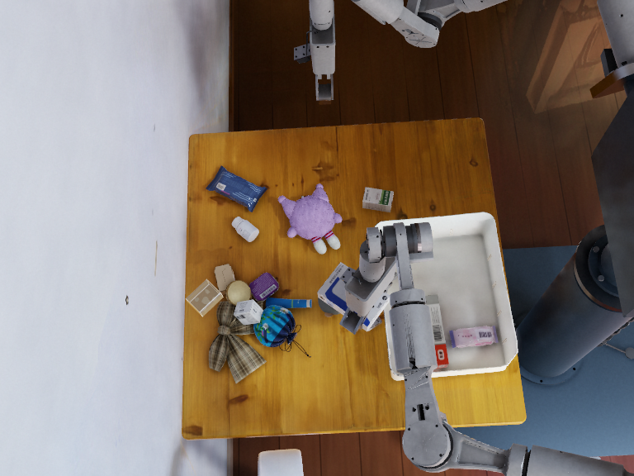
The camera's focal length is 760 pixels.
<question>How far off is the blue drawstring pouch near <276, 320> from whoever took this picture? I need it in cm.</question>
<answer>roughly 149 centimetres</answer>
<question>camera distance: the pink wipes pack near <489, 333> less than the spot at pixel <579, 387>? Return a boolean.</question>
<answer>true</answer>
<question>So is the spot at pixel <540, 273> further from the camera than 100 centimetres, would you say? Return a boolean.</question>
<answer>true</answer>
